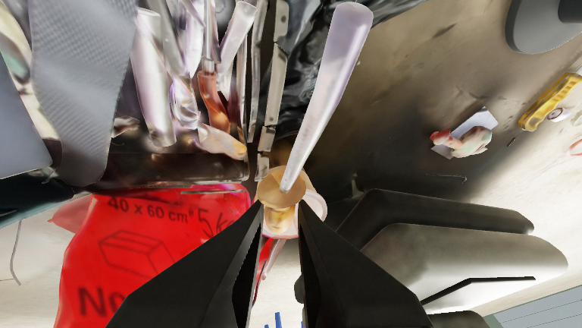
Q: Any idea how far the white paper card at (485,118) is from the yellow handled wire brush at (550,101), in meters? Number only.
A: 0.106
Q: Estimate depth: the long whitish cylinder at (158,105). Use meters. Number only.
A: 0.163
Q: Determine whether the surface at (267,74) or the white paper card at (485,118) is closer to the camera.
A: surface at (267,74)
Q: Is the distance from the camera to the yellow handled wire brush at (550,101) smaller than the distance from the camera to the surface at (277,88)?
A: No
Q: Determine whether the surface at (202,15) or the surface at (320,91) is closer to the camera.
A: surface at (320,91)
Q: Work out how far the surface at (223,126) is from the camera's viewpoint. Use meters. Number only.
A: 0.207
